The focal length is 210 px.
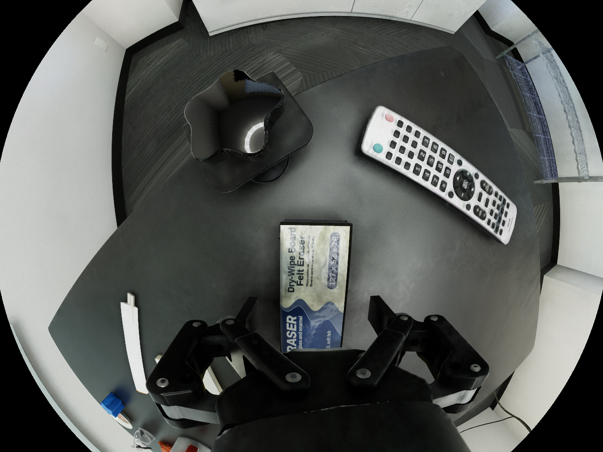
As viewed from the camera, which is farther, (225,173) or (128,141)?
(128,141)

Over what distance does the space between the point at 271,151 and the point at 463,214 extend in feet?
0.58

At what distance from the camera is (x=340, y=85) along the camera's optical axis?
0.16 m

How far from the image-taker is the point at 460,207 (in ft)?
0.50

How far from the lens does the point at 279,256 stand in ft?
0.58

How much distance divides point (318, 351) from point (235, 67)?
4.390 feet

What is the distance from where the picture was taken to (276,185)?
173mm

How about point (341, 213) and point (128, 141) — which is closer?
point (341, 213)

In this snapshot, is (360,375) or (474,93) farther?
(474,93)

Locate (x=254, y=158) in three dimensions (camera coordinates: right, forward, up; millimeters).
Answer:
(-20, 87, 29)

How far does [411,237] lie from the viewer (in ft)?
0.58

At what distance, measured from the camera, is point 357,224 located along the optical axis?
0.576 feet

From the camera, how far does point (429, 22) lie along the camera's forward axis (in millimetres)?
827

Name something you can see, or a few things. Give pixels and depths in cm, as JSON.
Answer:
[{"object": "black table clamp", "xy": [263, 129], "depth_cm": 8.0}, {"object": "whiteboard eraser box", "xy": [325, 264], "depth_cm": 14.8}, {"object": "remote control", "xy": [432, 162], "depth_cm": 14.7}, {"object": "white stick", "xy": [130, 327], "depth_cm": 18.2}]

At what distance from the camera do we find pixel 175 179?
0.17 metres

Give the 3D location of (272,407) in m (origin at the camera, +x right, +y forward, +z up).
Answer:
(-0.010, 0.053, -0.061)

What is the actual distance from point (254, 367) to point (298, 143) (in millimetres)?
129

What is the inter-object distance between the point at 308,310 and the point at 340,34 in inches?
57.99
